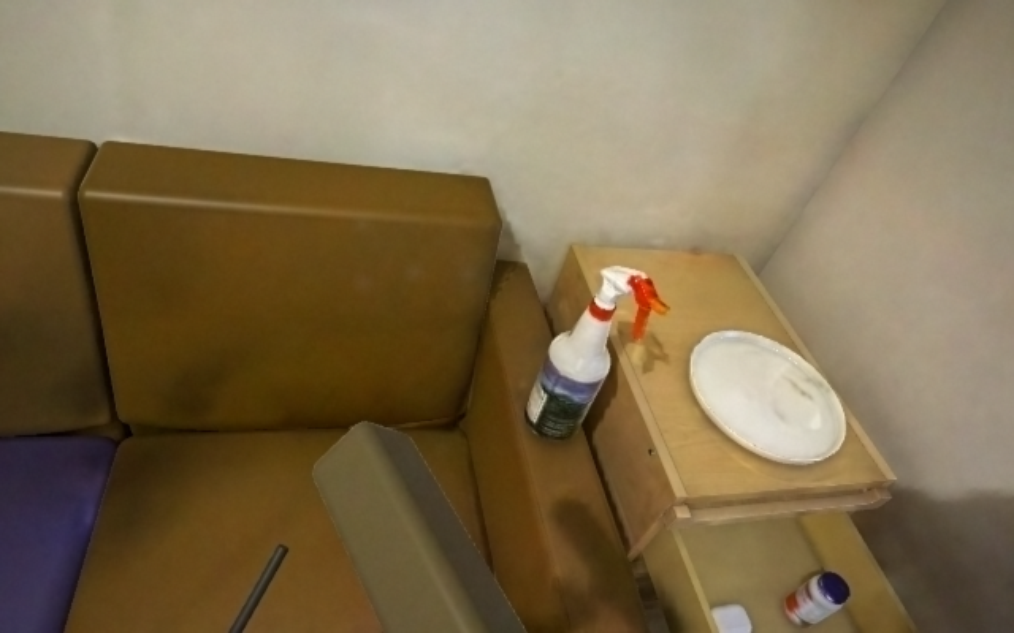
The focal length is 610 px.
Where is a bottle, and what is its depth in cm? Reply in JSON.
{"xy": [796, 605], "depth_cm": 93.5}
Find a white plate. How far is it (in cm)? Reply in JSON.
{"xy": [759, 388], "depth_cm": 101.7}
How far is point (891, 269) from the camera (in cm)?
109.0
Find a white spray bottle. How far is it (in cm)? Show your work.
Pixel: (585, 367)
Edges: (543, 361), (600, 388)
Apparent size = sqrt((600 - 543)^2 + (388 - 361)^2) = 63 px
True size ≈ 8.4 cm
Distance from the camera = focal length * true size / apparent size = 610 * 8.4 / 63 = 81.3 cm
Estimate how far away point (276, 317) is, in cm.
95.2
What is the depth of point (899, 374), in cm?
107.1
